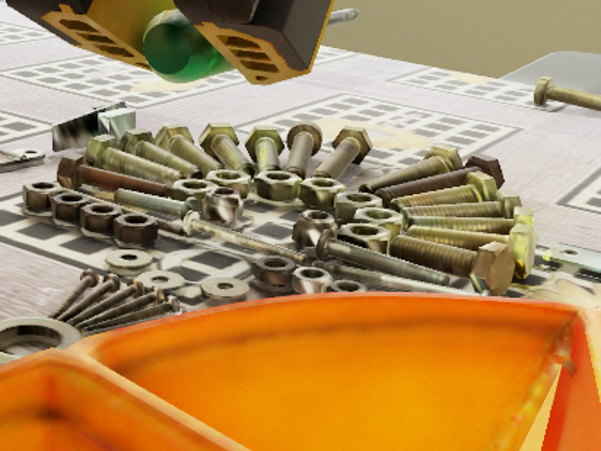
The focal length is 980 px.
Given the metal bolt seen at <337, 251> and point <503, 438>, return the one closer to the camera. point <503, 438>
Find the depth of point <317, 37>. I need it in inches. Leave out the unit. 11.1
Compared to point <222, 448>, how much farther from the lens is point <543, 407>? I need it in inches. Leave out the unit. 2.2
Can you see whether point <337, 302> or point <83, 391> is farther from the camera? point <337, 302>
